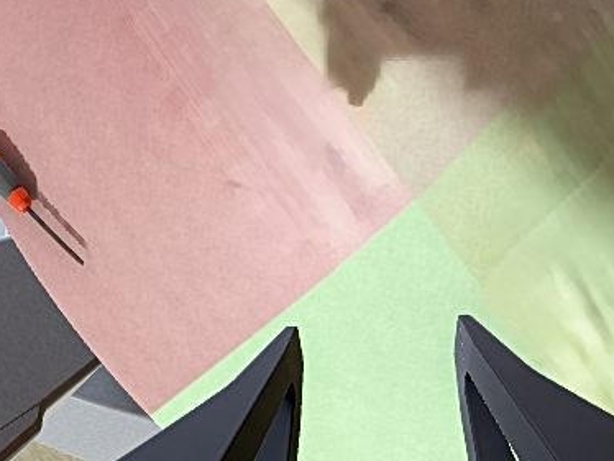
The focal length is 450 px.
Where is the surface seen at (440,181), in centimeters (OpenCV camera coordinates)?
(5.3, -1.9, 17.3)

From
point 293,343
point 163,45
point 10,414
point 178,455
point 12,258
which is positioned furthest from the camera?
point 12,258

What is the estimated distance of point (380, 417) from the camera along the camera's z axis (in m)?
0.194

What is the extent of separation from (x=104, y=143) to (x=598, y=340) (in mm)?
245

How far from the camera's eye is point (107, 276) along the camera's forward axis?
0.661 ft

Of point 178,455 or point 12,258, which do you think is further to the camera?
point 12,258

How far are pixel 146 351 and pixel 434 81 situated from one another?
0.178 meters

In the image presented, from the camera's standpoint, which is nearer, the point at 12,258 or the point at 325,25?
the point at 325,25

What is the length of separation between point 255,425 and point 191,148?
13.6 centimetres

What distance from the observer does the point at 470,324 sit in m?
0.097

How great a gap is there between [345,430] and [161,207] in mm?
131

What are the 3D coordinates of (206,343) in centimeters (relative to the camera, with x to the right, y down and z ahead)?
(-4.7, 5.1, 19.9)

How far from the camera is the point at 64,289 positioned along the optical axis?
20.7 centimetres

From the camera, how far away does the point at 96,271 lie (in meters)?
0.202

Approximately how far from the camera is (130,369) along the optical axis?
20.9 centimetres

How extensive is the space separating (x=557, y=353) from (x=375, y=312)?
0.287ft

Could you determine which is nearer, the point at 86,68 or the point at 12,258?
the point at 86,68

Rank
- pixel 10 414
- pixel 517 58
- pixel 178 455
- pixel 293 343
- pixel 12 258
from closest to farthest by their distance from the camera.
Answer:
pixel 178 455, pixel 293 343, pixel 517 58, pixel 10 414, pixel 12 258

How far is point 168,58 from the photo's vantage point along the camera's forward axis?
0.180 metres

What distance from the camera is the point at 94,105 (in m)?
0.189

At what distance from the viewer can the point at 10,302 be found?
1.163ft

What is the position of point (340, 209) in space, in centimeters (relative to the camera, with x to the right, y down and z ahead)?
(1.3, -0.9, 18.0)

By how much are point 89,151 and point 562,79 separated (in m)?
0.212
